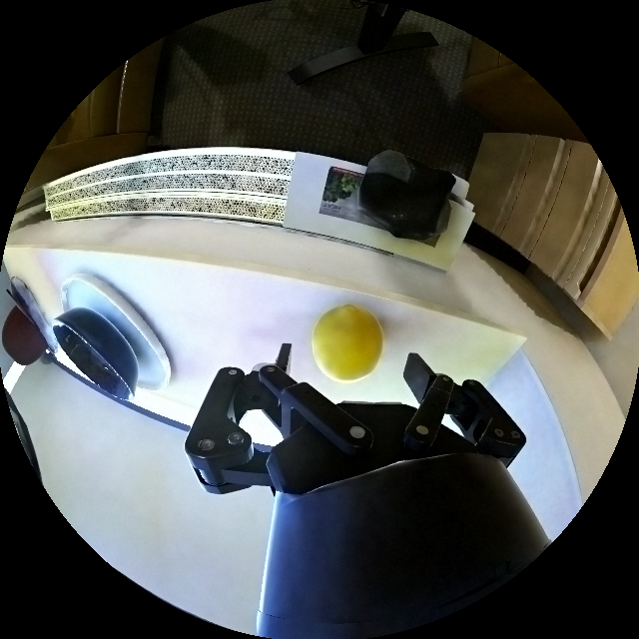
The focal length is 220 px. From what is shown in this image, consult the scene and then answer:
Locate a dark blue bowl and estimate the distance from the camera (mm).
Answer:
(96, 357), 265 mm

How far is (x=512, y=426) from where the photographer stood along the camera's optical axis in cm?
6.7

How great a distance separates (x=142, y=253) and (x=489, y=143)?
1.049 m

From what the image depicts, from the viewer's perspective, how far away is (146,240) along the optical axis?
241 mm

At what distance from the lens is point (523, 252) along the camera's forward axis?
408 millimetres

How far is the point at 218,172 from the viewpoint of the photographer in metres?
0.264

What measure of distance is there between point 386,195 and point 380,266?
10.3cm

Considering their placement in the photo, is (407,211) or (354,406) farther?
(407,211)

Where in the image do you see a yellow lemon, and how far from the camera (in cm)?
[337, 351], 16.9 cm

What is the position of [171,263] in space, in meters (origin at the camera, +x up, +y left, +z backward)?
(0.057, 0.150, -0.185)

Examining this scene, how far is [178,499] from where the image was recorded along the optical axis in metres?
0.269

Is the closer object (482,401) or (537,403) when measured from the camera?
(482,401)

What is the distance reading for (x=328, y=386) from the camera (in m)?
0.308

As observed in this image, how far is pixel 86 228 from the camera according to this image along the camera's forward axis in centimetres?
24.9

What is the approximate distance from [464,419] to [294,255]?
25.3 centimetres

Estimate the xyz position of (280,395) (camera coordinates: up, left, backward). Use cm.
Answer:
(-3.3, 1.7, -9.2)

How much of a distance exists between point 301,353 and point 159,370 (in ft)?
0.857

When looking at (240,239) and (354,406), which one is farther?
(240,239)

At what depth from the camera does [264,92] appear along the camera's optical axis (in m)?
0.516
